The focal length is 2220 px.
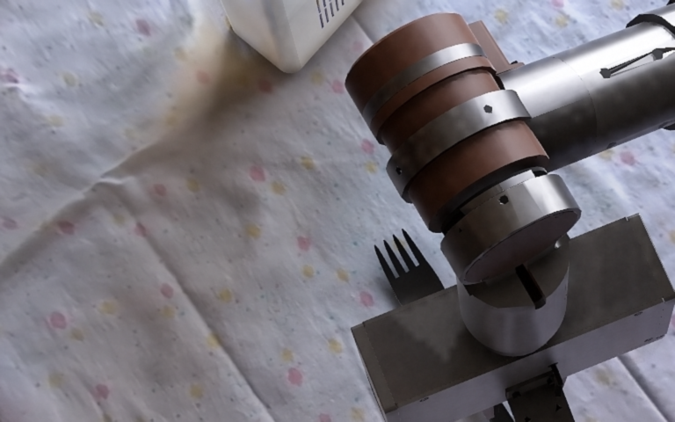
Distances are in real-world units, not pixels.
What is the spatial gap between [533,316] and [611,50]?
115 mm

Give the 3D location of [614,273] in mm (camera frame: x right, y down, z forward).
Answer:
(127, 29, 1019)

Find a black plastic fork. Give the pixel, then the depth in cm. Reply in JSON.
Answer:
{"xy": [422, 285], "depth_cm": 133.1}

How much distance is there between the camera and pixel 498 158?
2.838ft

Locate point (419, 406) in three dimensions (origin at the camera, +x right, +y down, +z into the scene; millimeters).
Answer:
(38, 90, 1024)

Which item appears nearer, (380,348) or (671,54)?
(671,54)

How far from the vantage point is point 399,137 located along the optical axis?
2.900 feet

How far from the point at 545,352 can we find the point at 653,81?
0.523 ft

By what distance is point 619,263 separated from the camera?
1020 millimetres

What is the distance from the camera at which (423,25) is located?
884mm

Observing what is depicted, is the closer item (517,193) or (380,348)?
(517,193)

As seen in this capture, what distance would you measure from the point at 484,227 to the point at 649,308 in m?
0.180

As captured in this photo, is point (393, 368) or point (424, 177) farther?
point (393, 368)

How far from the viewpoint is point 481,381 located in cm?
102.5

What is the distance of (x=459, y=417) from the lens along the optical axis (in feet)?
3.552

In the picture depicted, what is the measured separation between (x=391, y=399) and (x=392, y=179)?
0.507ft

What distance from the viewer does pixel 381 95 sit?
2.898 feet

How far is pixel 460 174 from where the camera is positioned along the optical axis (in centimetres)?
86.5
